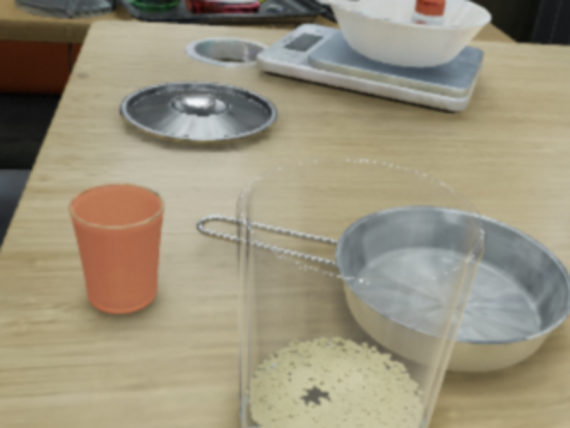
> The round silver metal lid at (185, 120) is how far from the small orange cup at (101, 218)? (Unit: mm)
192 mm
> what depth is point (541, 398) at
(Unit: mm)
303 mm
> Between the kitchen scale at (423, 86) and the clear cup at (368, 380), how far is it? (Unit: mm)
423 mm
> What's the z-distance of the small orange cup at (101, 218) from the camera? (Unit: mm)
344 mm
